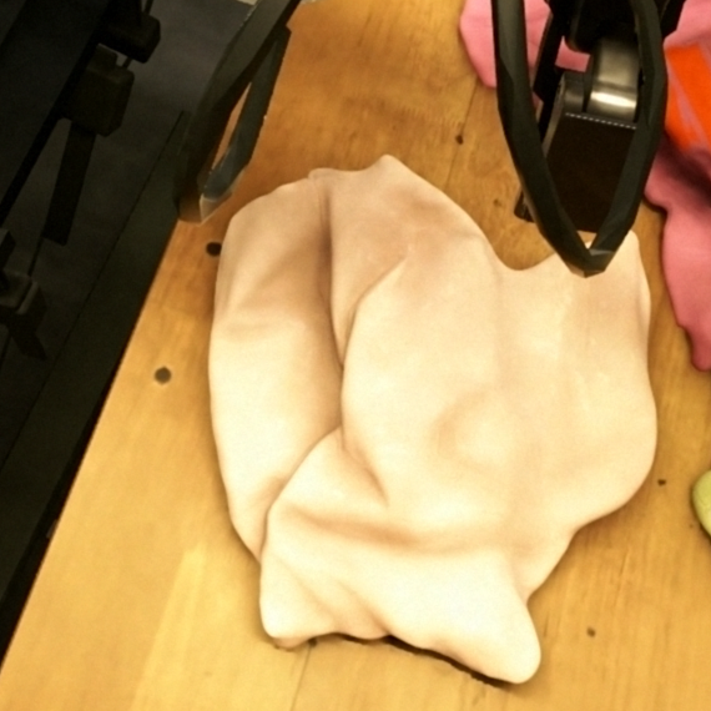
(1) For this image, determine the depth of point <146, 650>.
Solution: 63.9 cm
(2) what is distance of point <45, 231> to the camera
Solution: 91.4 cm
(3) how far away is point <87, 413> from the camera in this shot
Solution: 154.4 cm
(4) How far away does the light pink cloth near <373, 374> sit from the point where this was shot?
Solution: 62.3 cm
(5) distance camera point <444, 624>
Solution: 62.5 cm
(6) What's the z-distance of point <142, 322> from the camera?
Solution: 69.3 cm
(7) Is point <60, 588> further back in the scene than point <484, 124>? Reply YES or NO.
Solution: NO
